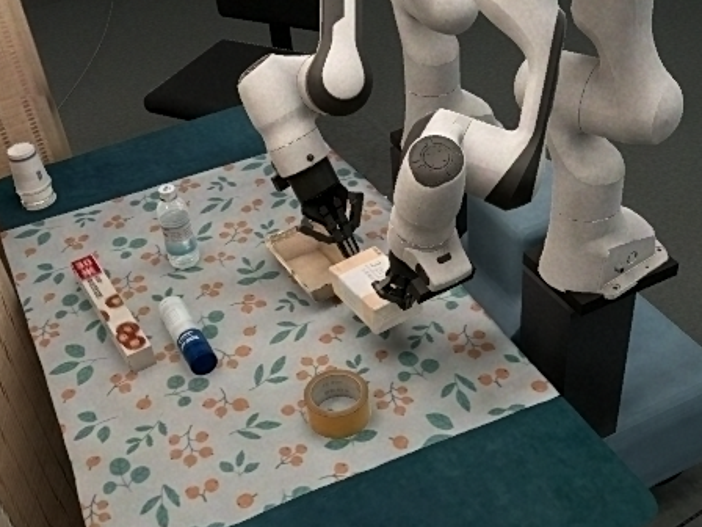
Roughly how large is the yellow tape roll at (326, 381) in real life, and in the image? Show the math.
Physical size ≈ 10.7 cm
Edges: (332, 370), (343, 437)
Apparent size = √((343 − 332)² + (437 − 370)²) = 68 px
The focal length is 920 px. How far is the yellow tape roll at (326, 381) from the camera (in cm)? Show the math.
Depth = focal length × physical size / apparent size = 920 × 10.7 / 68 = 144.8 cm
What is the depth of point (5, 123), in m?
2.002
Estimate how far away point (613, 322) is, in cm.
161.7
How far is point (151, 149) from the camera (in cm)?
208.1
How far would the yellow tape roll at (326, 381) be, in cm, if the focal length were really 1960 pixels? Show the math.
Depth = focal length × physical size / apparent size = 1960 × 10.7 / 68 = 308.4 cm
